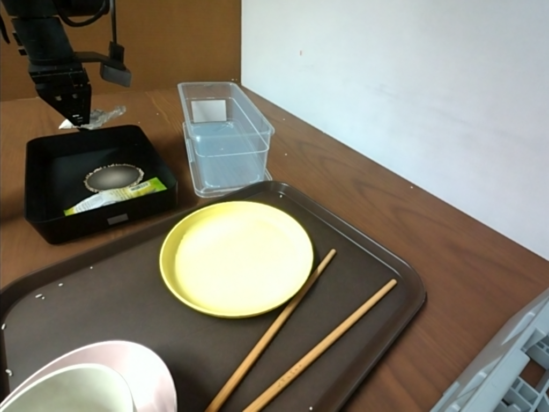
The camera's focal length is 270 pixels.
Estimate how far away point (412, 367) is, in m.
0.263
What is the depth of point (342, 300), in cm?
31.3
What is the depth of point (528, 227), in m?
0.406
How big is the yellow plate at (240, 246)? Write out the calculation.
True size ≈ 18.4 cm
Edges: (160, 259), (312, 259)
Size in the image = 312 - 160 = 152 px
